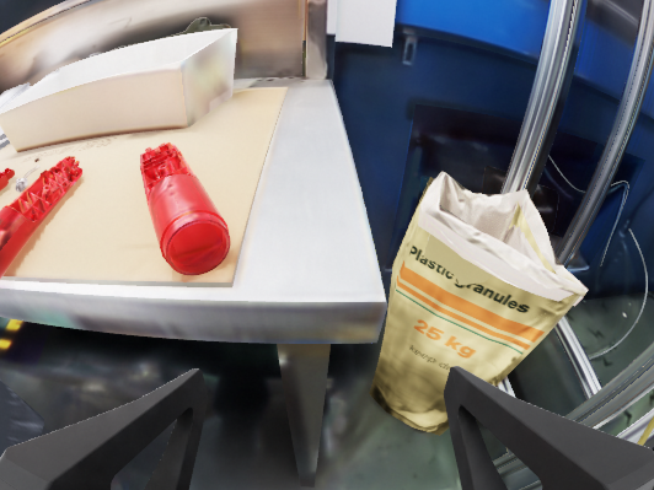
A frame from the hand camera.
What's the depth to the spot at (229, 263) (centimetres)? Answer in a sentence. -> From the lens, the spot at (229, 263) is about 15.9 cm away.
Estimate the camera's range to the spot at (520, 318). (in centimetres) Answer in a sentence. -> Seen from the camera, the spot at (520, 318) lies at a depth of 53.7 cm.
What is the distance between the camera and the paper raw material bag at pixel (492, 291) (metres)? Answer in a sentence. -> In this image, the depth of the paper raw material bag at pixel (492, 291) is roughly 0.541 m.
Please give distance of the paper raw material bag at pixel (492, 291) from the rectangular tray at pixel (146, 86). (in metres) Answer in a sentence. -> Between the paper raw material bag at pixel (492, 291) and the rectangular tray at pixel (146, 86), the distance is 0.617 m.
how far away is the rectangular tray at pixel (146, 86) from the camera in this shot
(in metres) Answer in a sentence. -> From where the picture was taken, the rectangular tray at pixel (146, 86) is about 0.281 m away.
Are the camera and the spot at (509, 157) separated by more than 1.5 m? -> no
